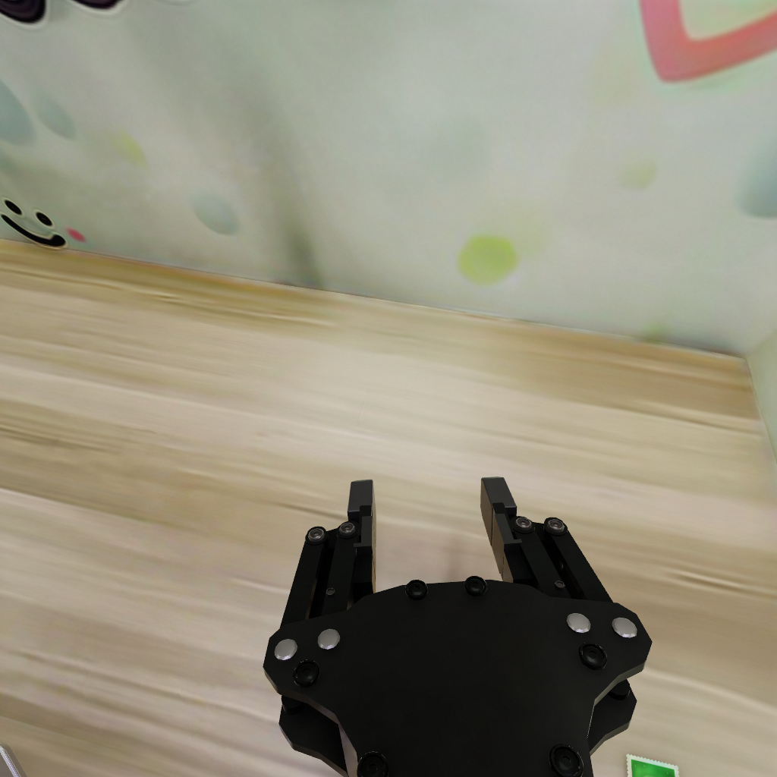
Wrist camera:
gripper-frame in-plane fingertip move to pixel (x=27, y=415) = Left by 27.8 centimetres, then down by 5.4 centimetres
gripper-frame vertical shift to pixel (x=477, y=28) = Up by 17.5 centimetres
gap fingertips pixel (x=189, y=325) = 29.7 centimetres
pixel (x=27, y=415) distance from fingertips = 32.8 centimetres
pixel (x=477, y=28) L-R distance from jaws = Right by 3.2 centimetres
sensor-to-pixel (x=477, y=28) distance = 23.4 centimetres
